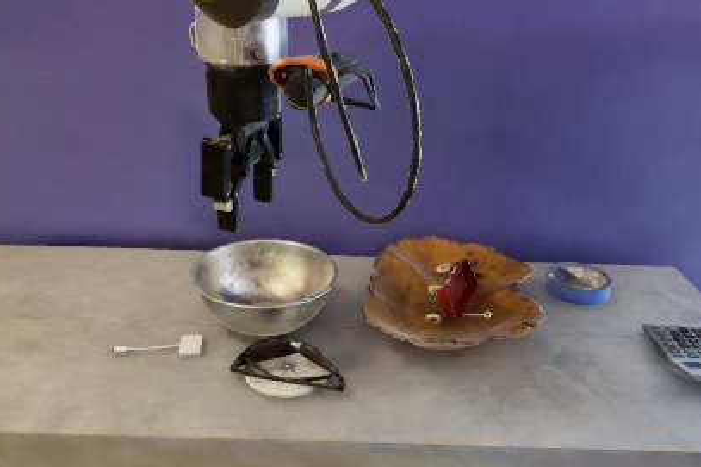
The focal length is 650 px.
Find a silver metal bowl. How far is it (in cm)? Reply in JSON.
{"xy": [264, 292], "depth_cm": 94.8}
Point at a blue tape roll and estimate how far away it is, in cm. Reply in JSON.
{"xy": [574, 297], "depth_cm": 95.9}
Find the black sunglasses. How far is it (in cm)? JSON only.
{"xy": [271, 350], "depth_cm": 78.9}
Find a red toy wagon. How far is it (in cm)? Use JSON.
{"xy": [452, 300], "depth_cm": 89.6}
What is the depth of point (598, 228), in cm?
108.6
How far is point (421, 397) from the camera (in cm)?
75.8
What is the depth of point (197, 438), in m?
0.687
